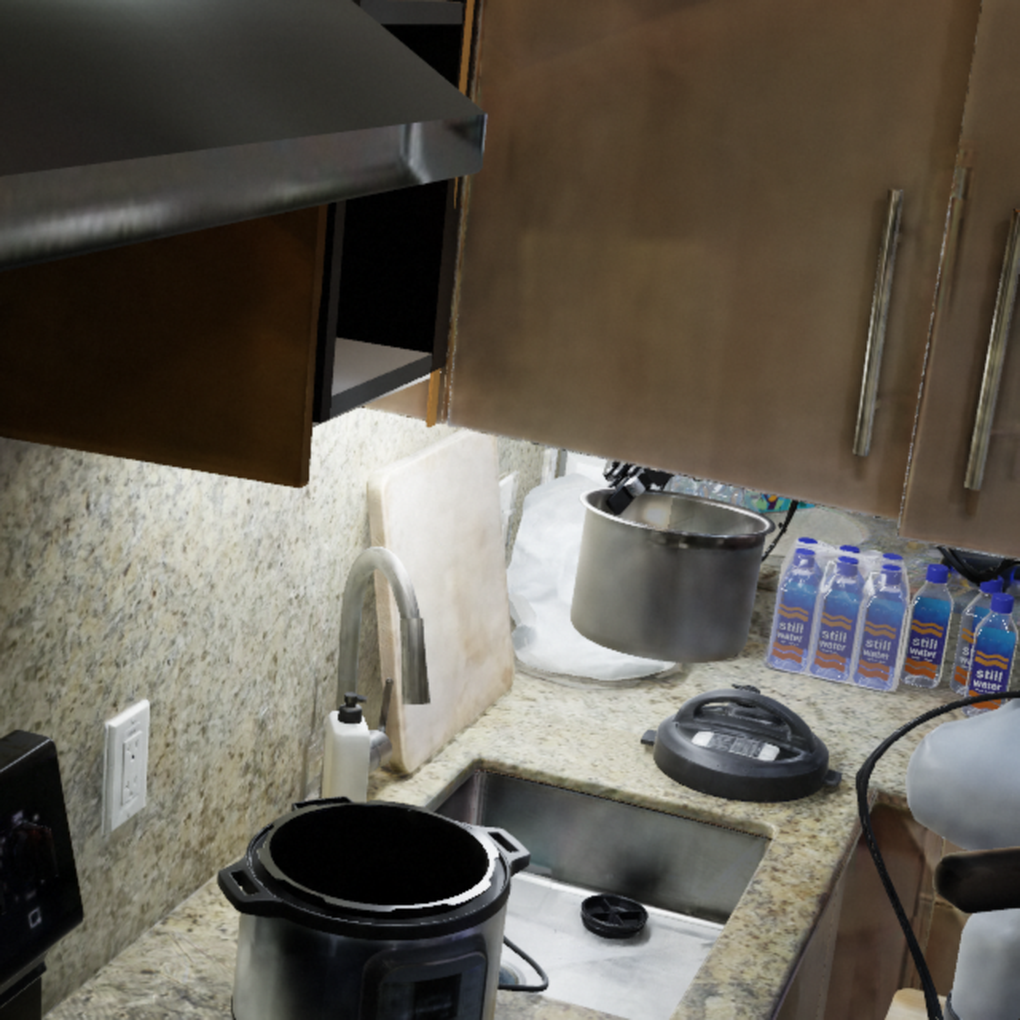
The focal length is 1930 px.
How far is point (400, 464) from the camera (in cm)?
233.4
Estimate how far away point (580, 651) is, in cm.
271.5
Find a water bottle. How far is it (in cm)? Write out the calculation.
Location: (1000, 662)
Edge pixels: (974, 643), (1015, 650)
Apparent size = √((1015 − 974)² + (650 − 643)²) = 42 px
True size ≈ 5.6 cm
Distance = focal length × true size ÷ apparent size = 1930 × 5.6 ÷ 42 = 257.3 cm
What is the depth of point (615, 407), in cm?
159.7
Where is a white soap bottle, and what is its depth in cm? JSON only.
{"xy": [337, 770], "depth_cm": 204.4}
